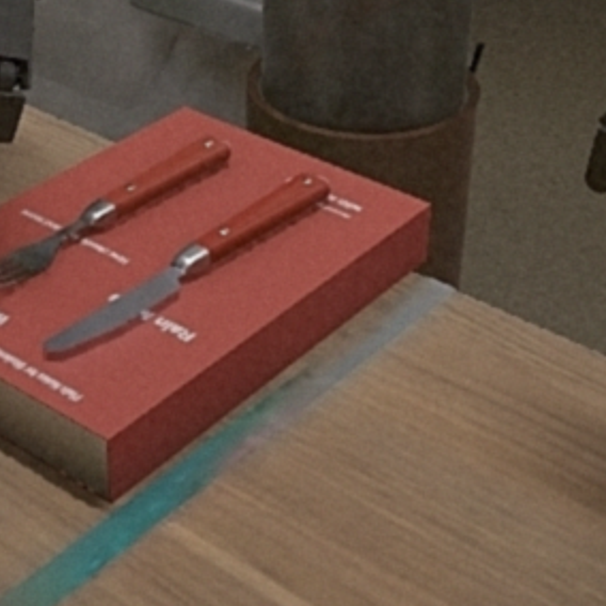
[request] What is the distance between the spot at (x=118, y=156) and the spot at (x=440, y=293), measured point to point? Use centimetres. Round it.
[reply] roughly 19 cm
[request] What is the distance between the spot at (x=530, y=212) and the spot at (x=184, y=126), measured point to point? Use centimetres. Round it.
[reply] roughly 174 cm
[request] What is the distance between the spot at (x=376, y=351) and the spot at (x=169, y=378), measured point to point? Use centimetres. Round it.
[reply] roughly 12 cm
